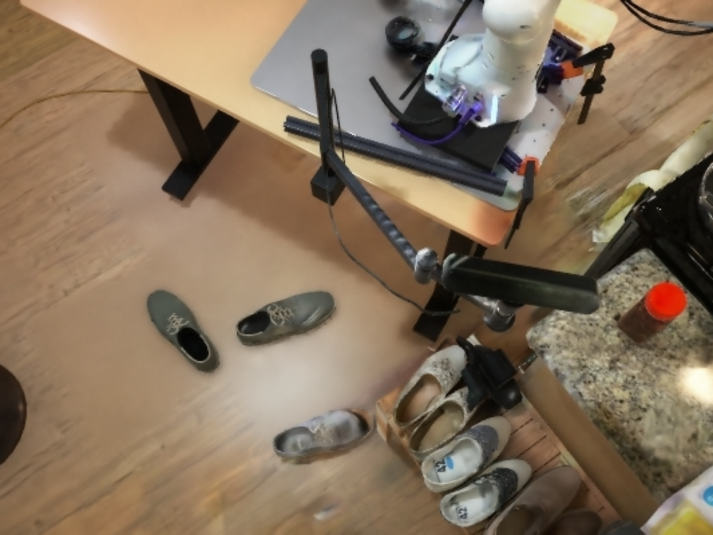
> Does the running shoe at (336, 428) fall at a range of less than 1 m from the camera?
No
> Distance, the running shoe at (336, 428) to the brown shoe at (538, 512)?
0.70 m
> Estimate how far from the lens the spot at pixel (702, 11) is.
2.50 m
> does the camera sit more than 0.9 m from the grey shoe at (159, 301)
Yes
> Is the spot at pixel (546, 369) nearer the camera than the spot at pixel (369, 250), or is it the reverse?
The spot at pixel (546, 369)
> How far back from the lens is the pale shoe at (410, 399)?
1.59 m
